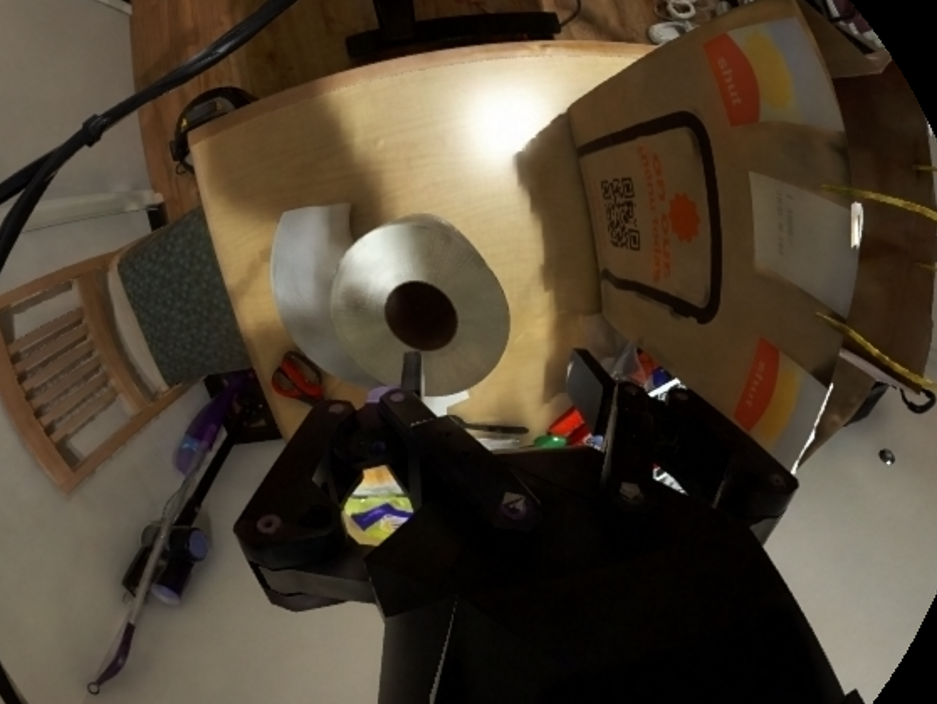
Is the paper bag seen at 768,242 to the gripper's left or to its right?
right
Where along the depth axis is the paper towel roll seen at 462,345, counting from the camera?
about 23.8 cm
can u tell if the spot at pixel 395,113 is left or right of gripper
left
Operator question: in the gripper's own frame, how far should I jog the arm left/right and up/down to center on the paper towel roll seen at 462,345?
0.8 cm left and 1.7 cm down
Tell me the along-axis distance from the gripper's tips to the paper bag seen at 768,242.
about 3.4 cm
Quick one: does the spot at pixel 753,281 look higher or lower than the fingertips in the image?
higher
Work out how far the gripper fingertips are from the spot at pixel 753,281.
about 20.5 cm
